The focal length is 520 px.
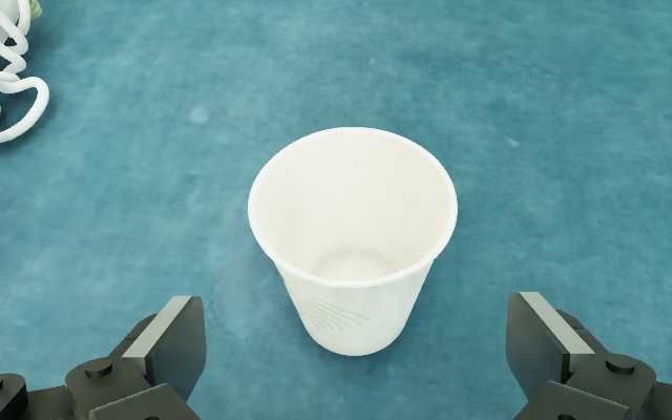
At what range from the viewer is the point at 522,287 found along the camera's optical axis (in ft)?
0.847

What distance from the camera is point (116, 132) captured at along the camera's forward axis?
33.5cm

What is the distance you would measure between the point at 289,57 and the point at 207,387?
23.9 cm

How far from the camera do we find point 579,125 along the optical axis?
1.062 feet

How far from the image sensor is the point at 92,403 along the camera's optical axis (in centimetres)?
9.1

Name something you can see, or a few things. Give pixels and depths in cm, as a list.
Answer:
- white garment steamer [6,86]: 33.0 cm
- paper cup [323,243]: 25.6 cm

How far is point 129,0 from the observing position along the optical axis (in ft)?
1.408

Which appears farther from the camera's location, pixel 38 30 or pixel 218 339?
pixel 38 30

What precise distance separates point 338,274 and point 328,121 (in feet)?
0.382

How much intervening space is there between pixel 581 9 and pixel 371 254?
27.7cm

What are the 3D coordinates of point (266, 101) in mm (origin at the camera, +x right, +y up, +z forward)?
(-47, 73, 348)

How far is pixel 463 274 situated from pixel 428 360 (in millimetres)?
50

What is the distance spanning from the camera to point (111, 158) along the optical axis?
322 millimetres

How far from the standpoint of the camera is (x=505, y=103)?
0.338 meters

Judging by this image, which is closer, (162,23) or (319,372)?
(319,372)

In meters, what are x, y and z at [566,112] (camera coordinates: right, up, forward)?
(0.147, 0.062, 0.331)

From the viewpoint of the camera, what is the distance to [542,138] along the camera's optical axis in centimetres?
31.8

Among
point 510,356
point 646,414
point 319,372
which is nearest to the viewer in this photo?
point 646,414
